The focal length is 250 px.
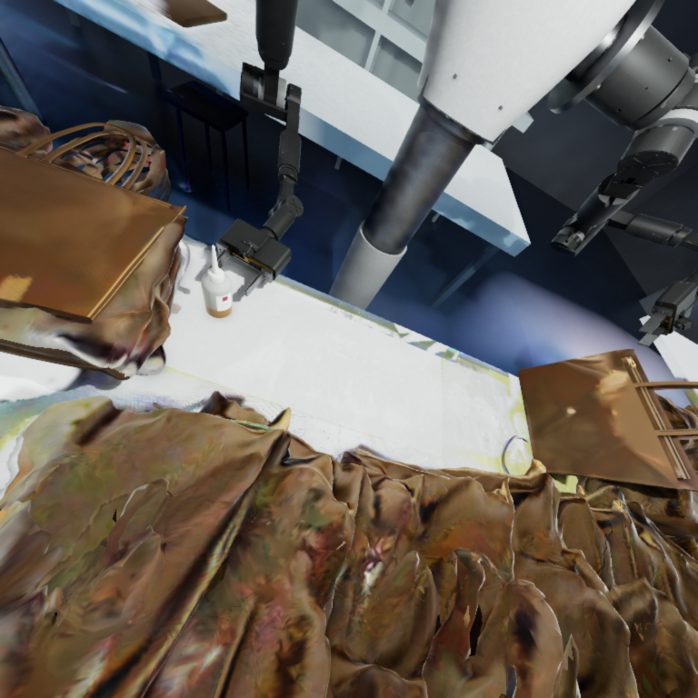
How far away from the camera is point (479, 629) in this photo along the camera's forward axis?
1.247 feet

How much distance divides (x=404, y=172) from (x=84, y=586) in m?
0.87

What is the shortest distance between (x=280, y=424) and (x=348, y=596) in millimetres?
263

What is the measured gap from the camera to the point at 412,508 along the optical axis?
41.0 centimetres

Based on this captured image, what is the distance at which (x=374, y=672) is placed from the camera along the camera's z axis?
11.65 inches

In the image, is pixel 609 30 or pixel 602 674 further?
pixel 609 30

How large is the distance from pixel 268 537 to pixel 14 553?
0.24 metres

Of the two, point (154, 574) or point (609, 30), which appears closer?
point (154, 574)

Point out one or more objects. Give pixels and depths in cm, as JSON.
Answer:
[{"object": "squeeze bottle", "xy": [215, 295], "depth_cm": 50.2}, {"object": "brown bag", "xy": [619, 417], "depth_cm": 65.6}]

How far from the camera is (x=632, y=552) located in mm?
501

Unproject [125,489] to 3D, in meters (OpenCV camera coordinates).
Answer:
(-0.295, 0.186, 0.331)

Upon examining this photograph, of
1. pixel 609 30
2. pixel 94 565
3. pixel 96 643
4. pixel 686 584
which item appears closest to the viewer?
pixel 96 643

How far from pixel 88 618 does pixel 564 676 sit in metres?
0.56

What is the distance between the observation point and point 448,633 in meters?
0.34

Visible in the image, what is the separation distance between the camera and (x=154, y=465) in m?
0.34

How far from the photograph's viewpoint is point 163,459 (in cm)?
34.6

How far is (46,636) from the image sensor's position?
215 mm

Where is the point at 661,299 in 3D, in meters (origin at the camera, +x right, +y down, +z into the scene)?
(0.857, -0.136, 0.687)
